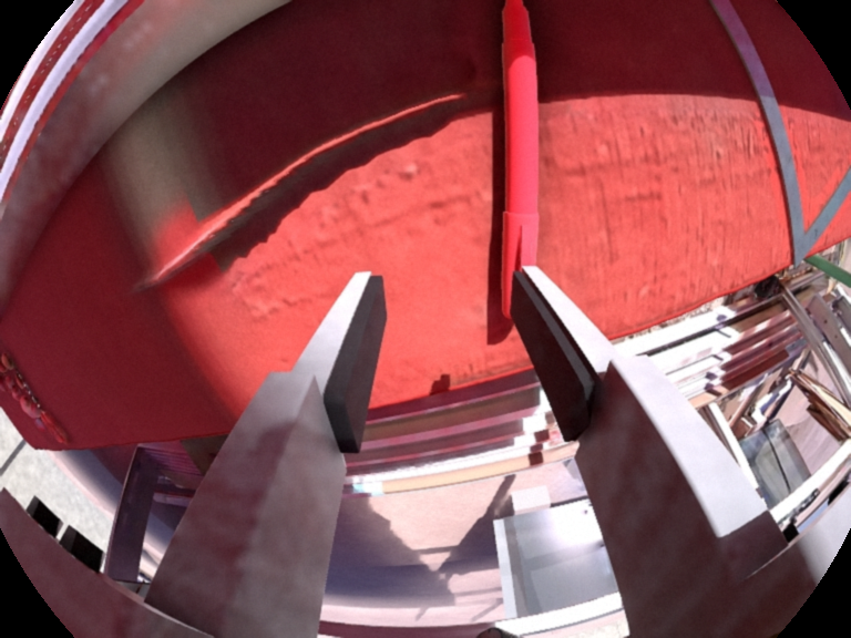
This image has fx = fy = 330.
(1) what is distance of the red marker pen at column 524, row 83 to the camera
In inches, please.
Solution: 3.2 inches
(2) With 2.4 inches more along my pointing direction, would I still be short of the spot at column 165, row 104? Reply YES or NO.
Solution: NO
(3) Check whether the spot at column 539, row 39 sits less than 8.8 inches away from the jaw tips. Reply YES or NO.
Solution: YES
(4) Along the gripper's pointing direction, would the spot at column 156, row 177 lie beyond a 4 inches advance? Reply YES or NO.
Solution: NO
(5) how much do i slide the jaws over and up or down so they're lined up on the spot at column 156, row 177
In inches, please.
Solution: left: 5.0 inches and up: 1.6 inches
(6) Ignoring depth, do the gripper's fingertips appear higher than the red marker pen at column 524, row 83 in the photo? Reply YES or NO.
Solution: NO
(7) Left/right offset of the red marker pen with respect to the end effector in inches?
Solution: right: 1.0 inches
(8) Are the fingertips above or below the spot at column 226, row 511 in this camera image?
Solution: above
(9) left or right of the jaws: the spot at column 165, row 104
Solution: left
